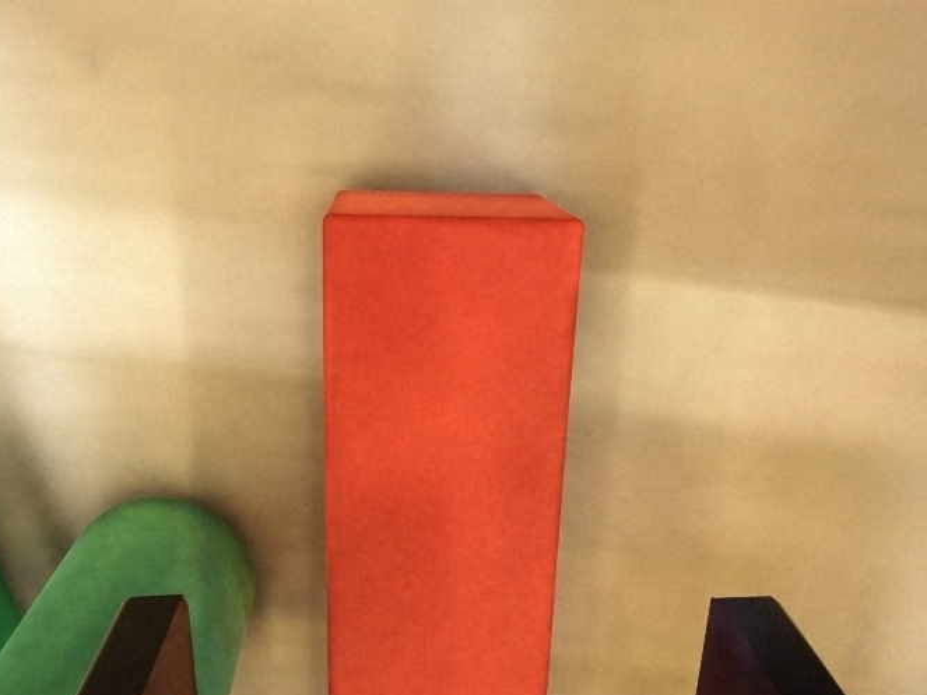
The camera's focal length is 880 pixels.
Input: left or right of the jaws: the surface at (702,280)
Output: right
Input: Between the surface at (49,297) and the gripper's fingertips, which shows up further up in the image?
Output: the surface at (49,297)
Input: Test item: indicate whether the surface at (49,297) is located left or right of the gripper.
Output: left
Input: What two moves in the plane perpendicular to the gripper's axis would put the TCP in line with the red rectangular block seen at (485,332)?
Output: right 0.7 cm, up 2.6 cm
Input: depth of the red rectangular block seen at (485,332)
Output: 12.5 cm
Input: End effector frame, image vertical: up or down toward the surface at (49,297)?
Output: up
